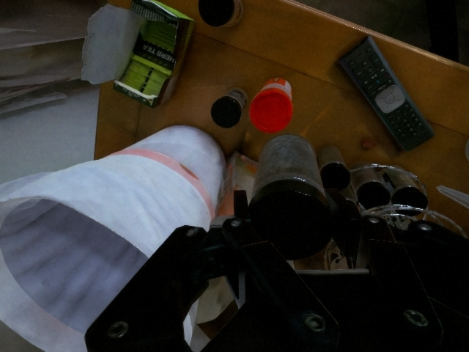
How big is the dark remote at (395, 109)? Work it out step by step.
True span ≈ 18.8 cm
Edges: (352, 45), (419, 145)
Apparent span = √((419 − 352)² + (145 − 45)²) = 120 px
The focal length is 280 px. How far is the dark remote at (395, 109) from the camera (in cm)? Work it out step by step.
Distance = focal length × true span ÷ apparent span = 280 × 18.8 ÷ 120 = 43.9 cm
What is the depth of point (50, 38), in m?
0.848
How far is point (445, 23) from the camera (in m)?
0.992
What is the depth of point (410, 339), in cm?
6.5
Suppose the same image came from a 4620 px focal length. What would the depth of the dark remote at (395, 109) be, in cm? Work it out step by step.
Distance = focal length × true span ÷ apparent span = 4620 × 18.8 ÷ 120 = 723.8 cm
